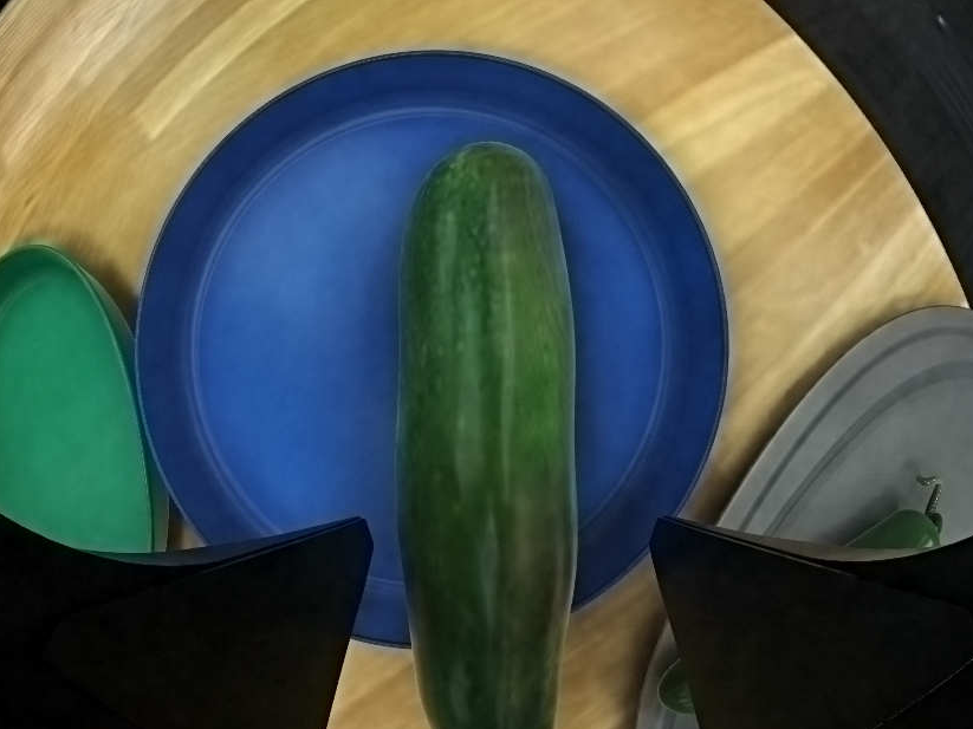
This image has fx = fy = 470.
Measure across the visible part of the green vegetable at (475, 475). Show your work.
True span ≈ 4.1 cm
Opposite edges: (395, 476), (575, 474)
Span in the image = √((575 - 395)² + (476 - 474)²) = 180 px
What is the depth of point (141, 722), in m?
0.031
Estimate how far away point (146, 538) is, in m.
0.146
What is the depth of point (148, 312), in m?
0.119
